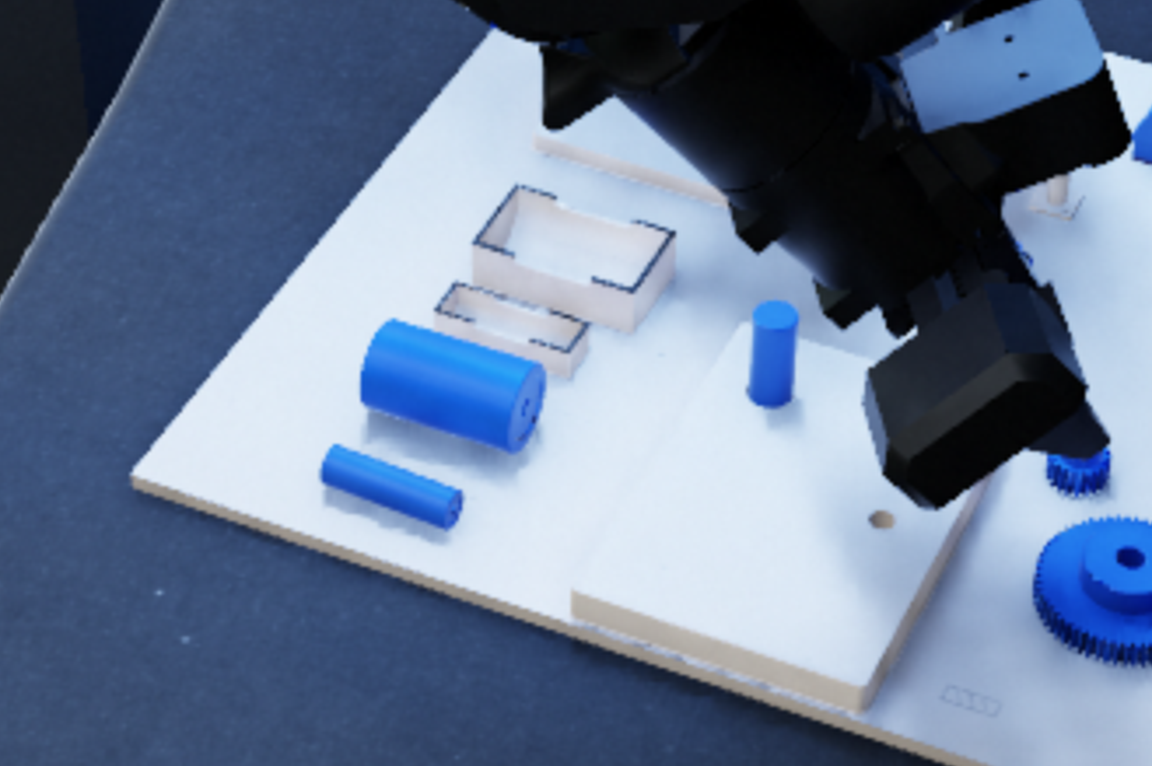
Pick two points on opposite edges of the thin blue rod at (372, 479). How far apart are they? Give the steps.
Real size ≈ 5.1 cm
Edge pixels: (322, 461), (461, 513)
Apparent size = √((461 - 322)² + (513 - 461)²) = 148 px
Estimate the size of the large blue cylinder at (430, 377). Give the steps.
Real size ≈ 6.5 cm
Edge pixels: (364, 357), (540, 412)
Apparent size = √((540 - 364)² + (412 - 357)²) = 184 px
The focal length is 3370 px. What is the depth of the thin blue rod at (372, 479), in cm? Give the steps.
Distance from the camera = focal length · real size / apparent size = 3370 · 5.1 / 148 = 116.1 cm
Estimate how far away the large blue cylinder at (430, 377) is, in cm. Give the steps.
Distance from the camera = focal length · real size / apparent size = 3370 · 6.5 / 184 = 119.0 cm
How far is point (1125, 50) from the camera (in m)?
1.381
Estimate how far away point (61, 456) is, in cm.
118.5
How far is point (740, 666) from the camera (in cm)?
110.6
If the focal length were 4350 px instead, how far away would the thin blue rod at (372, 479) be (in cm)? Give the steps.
Distance from the camera = focal length · real size / apparent size = 4350 · 5.1 / 148 = 149.9 cm
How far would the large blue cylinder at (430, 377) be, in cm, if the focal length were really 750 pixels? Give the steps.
Distance from the camera = focal length · real size / apparent size = 750 · 6.5 / 184 = 26.5 cm
